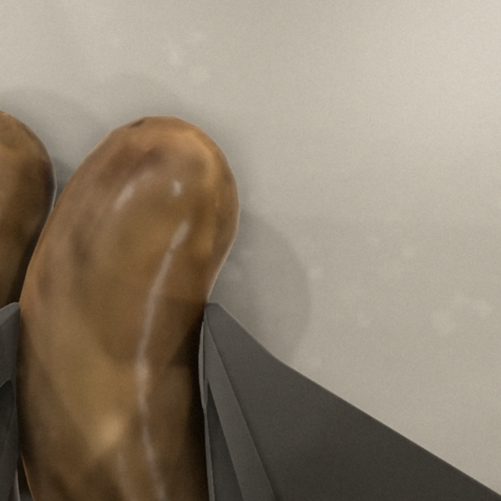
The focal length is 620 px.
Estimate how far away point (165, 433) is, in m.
0.099
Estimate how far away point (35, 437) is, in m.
0.099
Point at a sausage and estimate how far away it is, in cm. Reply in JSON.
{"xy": [132, 219], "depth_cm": 9.9}
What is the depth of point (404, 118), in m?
0.146
